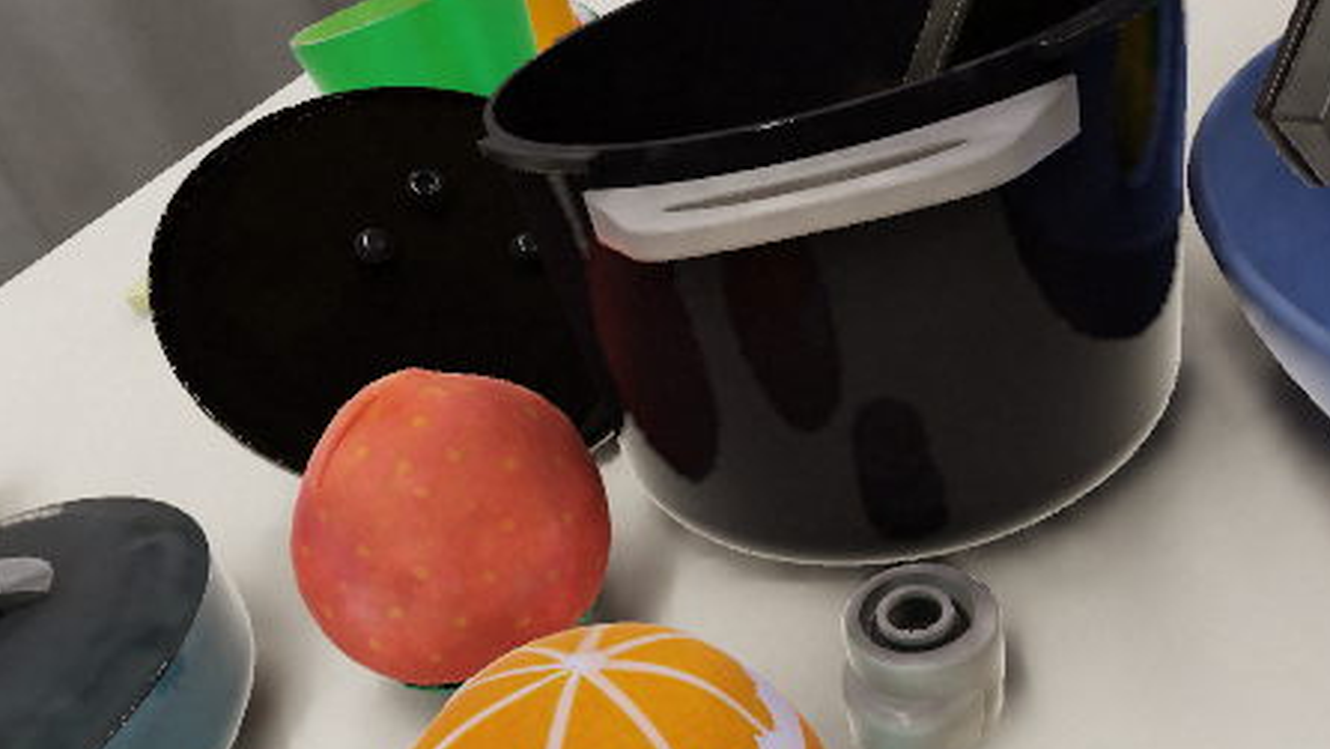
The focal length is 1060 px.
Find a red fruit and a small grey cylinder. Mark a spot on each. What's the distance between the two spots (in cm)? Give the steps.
Red fruit: pixel (430, 550), depth ≈ 15.8 cm
Small grey cylinder: pixel (928, 619), depth ≈ 15.4 cm
Difference across the image ≈ 7.4 cm
Depth difference = 15.8 − 15.4 = 0.4 cm
Straight-line distance = √(difference across the image² + depth difference²) = √(7.4² + 0.4²) = 7.4 cm
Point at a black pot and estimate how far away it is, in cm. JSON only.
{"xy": [717, 237], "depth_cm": 12.2}
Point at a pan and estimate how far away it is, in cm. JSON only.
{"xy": [177, 729], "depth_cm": 17.0}
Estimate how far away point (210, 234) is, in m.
0.245
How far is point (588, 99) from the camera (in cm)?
21.6
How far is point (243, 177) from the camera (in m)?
0.255
